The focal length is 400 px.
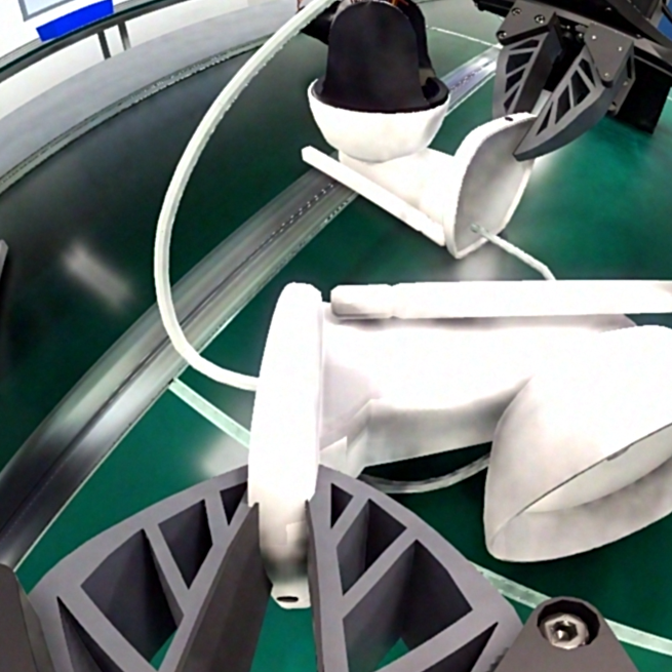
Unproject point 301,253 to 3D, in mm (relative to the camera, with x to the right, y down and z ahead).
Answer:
(-20, -47, 229)

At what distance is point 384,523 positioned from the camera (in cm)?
6.0

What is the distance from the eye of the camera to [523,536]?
0.116m

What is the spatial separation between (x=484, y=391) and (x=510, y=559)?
0.059m

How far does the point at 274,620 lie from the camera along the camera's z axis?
12.3cm

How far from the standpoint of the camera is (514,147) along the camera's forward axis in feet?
0.601

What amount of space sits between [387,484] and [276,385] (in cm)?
8.2

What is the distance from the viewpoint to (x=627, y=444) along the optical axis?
6.1 cm

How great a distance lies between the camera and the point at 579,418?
0.241ft

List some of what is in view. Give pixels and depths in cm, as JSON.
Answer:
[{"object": "white holder", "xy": [615, 435], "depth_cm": 6.4}]

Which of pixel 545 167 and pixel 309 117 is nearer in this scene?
pixel 545 167

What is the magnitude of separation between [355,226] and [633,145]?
36.2 centimetres

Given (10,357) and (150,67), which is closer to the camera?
(10,357)

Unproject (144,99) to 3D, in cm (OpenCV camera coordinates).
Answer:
(-25.4, -30.8, 42.4)

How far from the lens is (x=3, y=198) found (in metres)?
0.316

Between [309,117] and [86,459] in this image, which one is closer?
[86,459]

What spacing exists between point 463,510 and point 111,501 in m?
0.148

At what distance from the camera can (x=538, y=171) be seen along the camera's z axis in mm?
281
